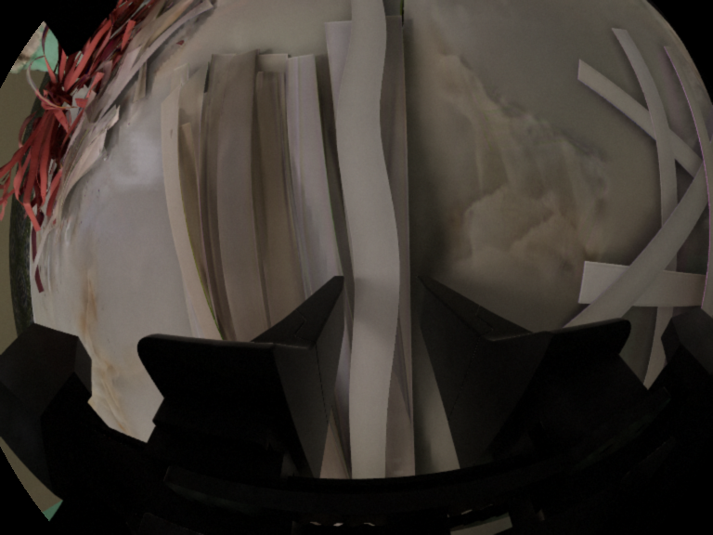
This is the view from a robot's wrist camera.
Input: need to line up on the cream-white strip seen at 185,245, how much each way
Answer in centimeters.
Output: 9.2 left, then 1.6 up
Input: how far should the hand go to the side and up or down to be in front of the grey-beige strip seen at 274,180
Answer in centimeters.
Output: 4.6 left, then 4.1 up
Input: distance camera the grey-beige strip seen at 274,180
Answer in centimeters. Just the number.
Output: 11.5
Input: How far would my fingertips travel in a straight line to get to the greyish-taupe strip seen at 229,183 in centimeters? Just the number.
Output: 8.3
Input: What's the distance from the claw tips to pixel 277,242 in centimeters? Just the number.
Output: 4.7
